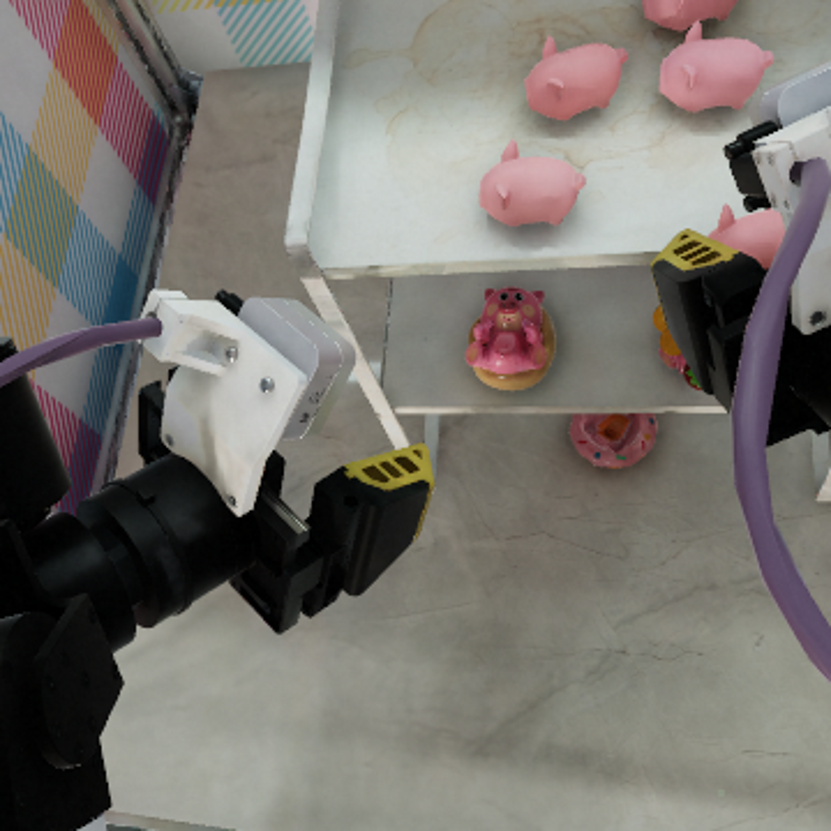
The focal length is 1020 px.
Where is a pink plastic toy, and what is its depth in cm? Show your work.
Location: (698, 75)
Opposite edges: (671, 52), (752, 92)
Span in pixels = √((752 - 671)² + (92 - 52)²) = 90 px
Real span ≈ 4.1 cm
Distance = focal length × real span / span in pixels = 1020 × 4.1 / 90 = 46.5 cm
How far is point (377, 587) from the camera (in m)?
0.780
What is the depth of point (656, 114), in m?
0.489
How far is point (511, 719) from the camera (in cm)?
71.6
